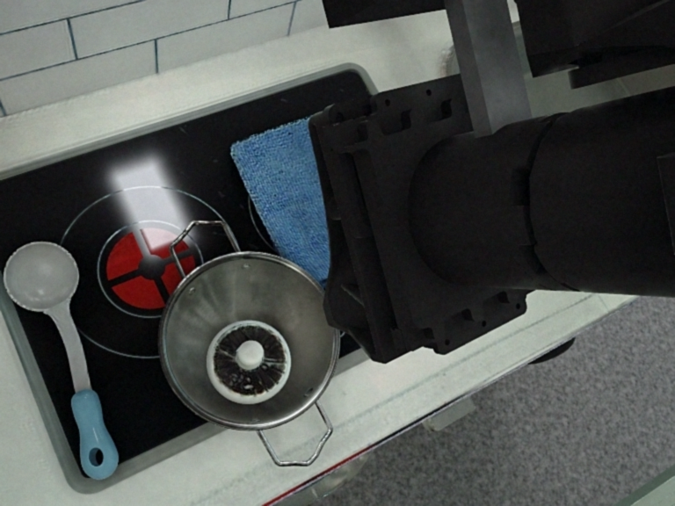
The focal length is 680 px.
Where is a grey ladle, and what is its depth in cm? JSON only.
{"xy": [55, 279], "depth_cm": 38.3}
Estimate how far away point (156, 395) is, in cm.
37.5
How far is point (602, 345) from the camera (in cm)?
118.9
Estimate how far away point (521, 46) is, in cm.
55.3
